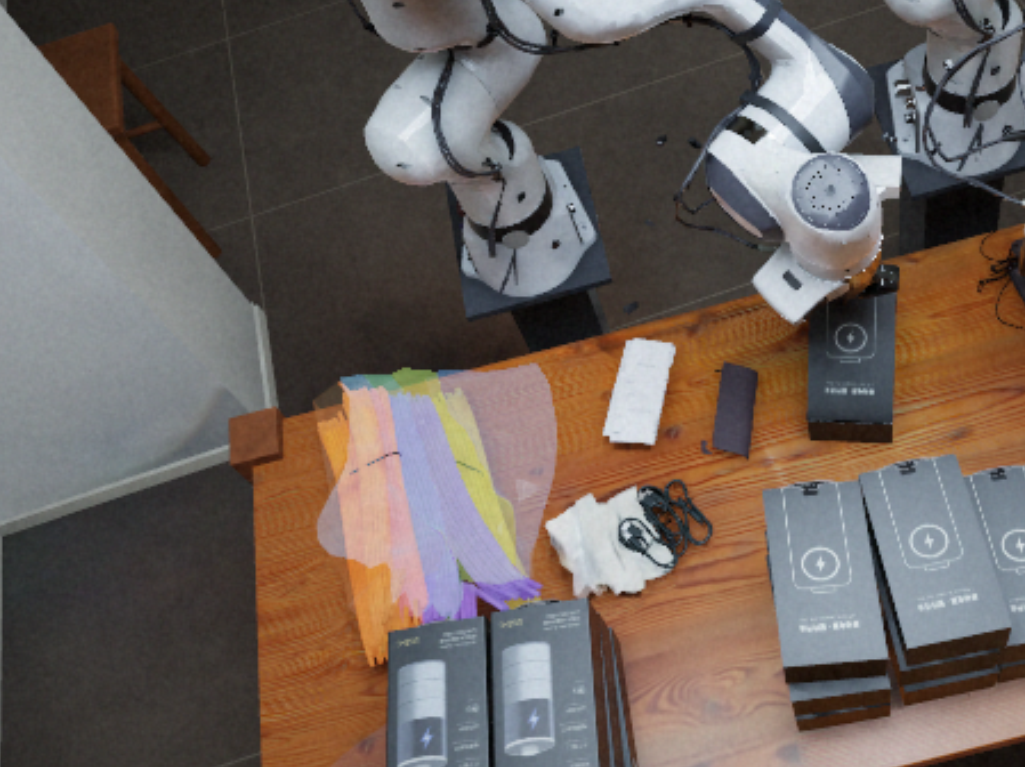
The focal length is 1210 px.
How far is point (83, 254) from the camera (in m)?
1.85
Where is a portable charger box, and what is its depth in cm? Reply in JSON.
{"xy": [432, 690], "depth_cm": 117.6}
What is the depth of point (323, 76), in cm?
292.6
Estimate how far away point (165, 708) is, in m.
2.17
